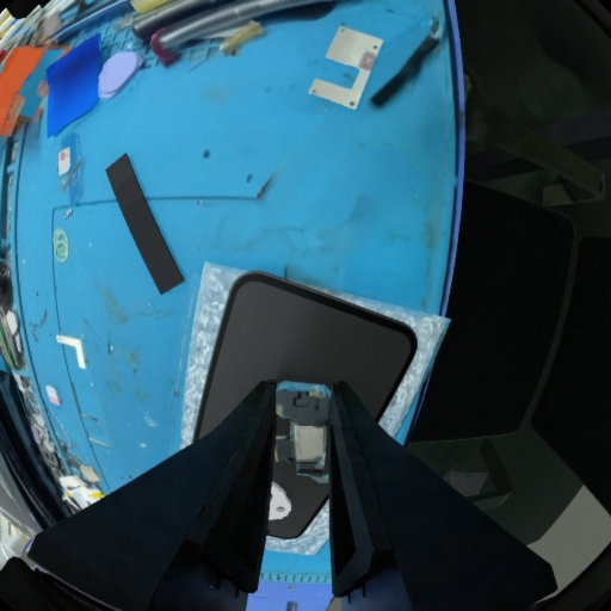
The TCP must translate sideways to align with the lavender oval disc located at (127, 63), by 3 inches to the left.
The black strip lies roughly 3 inches from the fingertips.
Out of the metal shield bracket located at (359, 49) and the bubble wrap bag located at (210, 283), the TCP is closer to the bubble wrap bag.
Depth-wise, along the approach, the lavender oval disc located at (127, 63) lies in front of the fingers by 2 inches.
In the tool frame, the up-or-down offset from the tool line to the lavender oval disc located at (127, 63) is 5 inches up.
